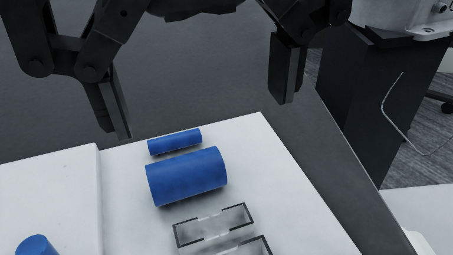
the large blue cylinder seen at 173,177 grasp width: 0.032 m
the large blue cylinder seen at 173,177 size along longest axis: 0.058 m
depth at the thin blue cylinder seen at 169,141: 0.275 m
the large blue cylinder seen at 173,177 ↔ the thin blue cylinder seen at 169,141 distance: 0.060 m
